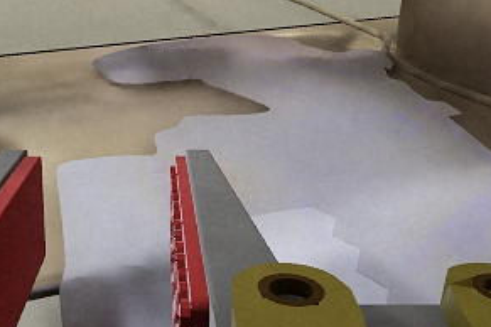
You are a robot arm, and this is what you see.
Along the gripper's pointing direction, how far is the fingertip plane from point (431, 69)?
(A) 142.2 cm (B) 68.2 cm (C) 32.7 cm (D) 15.7 cm
-> D
What's the along-axis gap between the gripper tips and point (108, 181)?
(A) 0.9 cm (B) 4.6 cm (C) 0.4 cm (D) 2.1 cm
-> B
Is the gripper lined up with point (156, 159) to within 2.6 cm?
(A) Yes (B) No
-> A
If you want to line up with point (431, 69), is it a left or a right move?
(A) right (B) left
-> A
